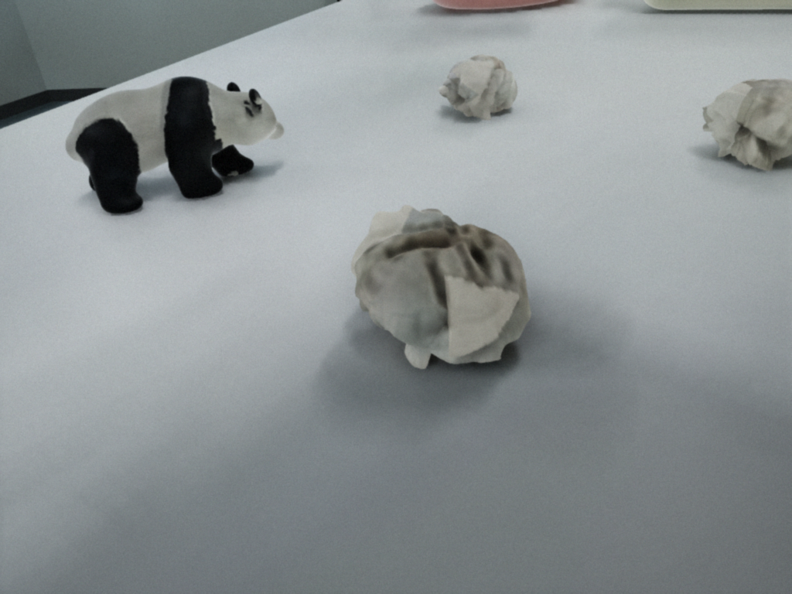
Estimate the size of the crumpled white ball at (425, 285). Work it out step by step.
Physical size ~ 4.0 cm
Endpoints: (355, 293), (524, 275)
Apparent size = sqrt((524 - 355)**2 + (293 - 275)**2) = 170 px
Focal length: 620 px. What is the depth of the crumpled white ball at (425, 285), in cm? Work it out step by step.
Distance from the camera = focal length * physical size / apparent size = 620 * 4.0 / 170 = 14.6 cm
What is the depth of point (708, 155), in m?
0.25
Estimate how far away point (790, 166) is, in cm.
23.2
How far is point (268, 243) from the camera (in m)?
0.21
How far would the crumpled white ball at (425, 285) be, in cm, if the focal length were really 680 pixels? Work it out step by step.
Distance from the camera = focal length * physical size / apparent size = 680 * 4.0 / 170 = 16.0 cm
